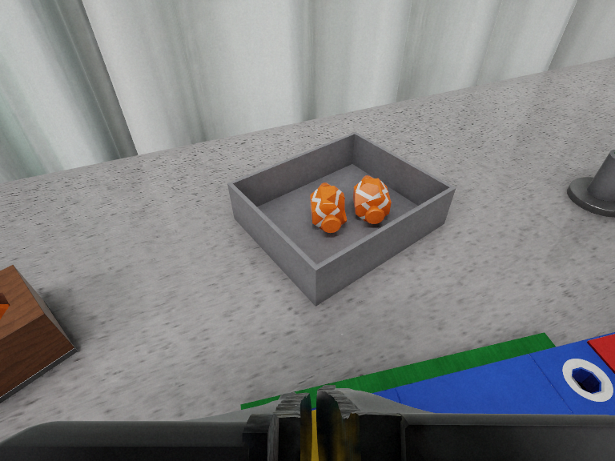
> i need the depth for the point at (532, 167)
Measure in centimeters.
33.1 centimeters
> What's the camera depth reading for the point at (93, 264), in centimeters?
25.1 centimeters
> Which of the point at (379, 143) and the point at (122, 358) is at the front, depth-wise?
the point at (122, 358)
> Looking at this photo, what's the depth of the point at (273, 39), in centimeters?
34.3 centimeters
